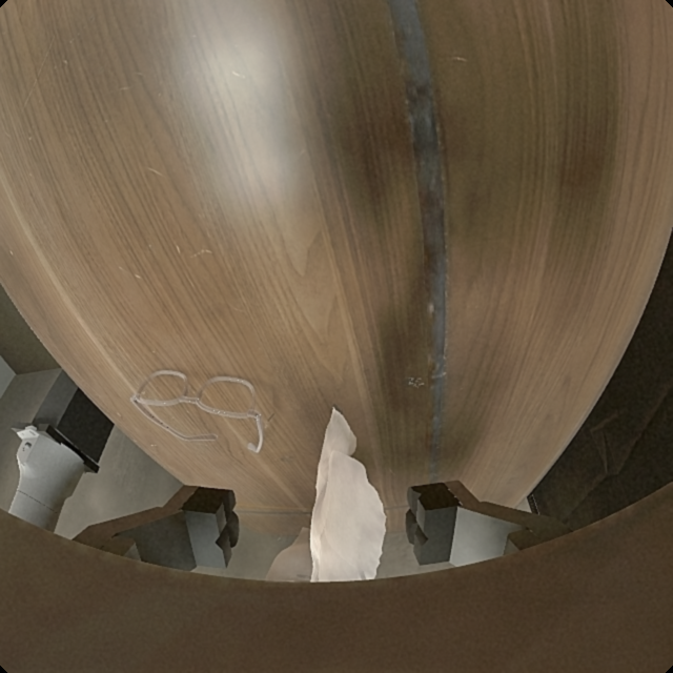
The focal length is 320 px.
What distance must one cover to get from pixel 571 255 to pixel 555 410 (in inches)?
10.01

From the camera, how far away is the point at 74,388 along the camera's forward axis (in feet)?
1.809

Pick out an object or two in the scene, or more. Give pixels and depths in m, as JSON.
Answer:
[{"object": "clear glasses", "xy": [231, 403], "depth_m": 0.299}, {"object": "white tissue", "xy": [354, 514], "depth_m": 0.086}]

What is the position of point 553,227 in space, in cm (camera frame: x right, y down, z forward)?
(17.0, -8.5, 20.5)

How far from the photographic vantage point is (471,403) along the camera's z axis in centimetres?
35.3

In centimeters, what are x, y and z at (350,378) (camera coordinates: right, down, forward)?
(1.4, 4.2, 32.2)

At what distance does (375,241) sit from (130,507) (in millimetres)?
1243

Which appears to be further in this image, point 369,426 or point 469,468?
point 469,468

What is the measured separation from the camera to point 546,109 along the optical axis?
0.147 meters

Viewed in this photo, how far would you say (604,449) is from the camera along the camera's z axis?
373 mm

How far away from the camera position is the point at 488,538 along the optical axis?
0.189 ft

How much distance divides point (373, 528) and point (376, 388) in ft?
0.839

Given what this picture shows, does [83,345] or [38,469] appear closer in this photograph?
[83,345]

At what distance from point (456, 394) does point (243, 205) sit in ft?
0.941

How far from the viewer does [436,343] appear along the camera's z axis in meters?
0.289

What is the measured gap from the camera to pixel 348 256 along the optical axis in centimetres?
23.2

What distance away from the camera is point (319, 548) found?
0.107 meters
